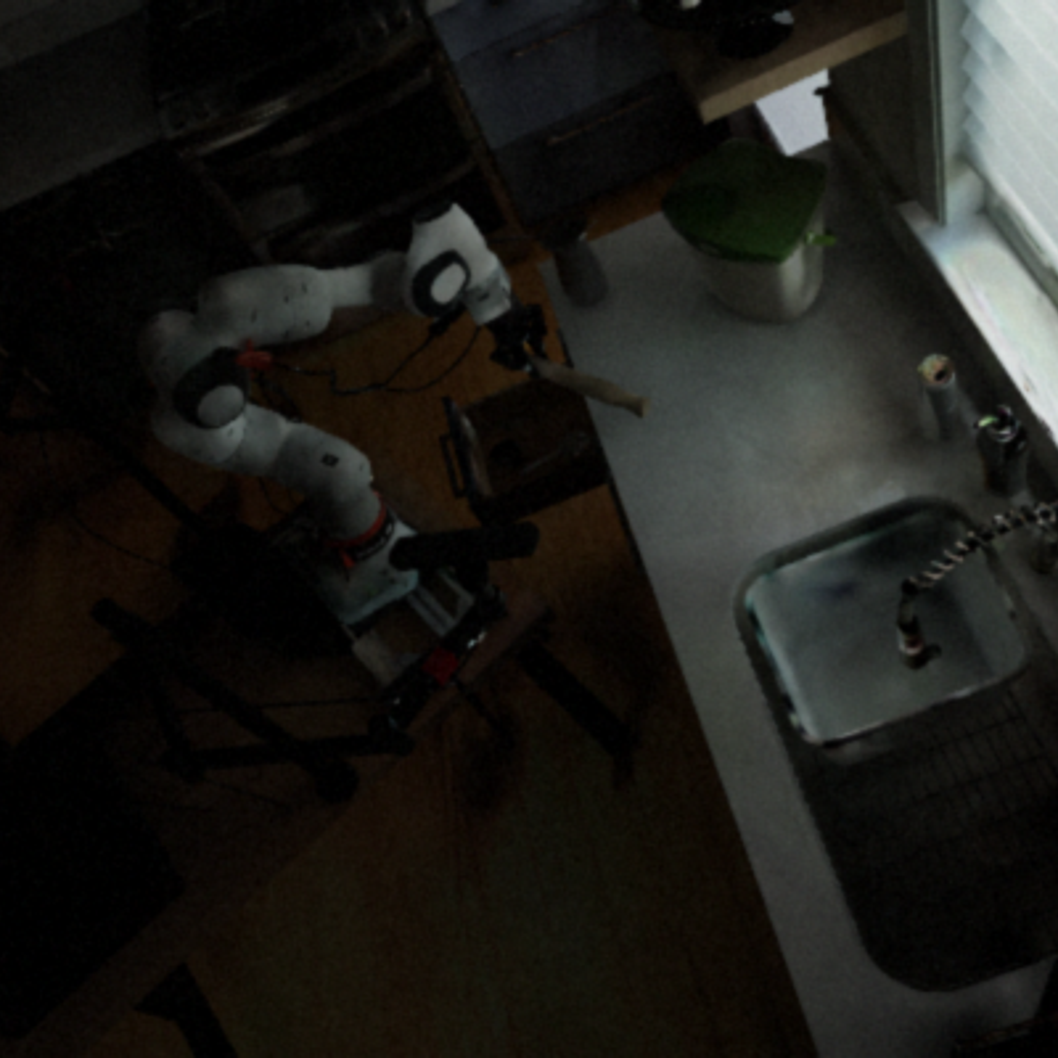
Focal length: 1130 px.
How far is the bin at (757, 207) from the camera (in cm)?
193.5
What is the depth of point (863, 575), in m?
1.85
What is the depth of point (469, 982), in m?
2.50
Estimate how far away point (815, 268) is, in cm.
194.8
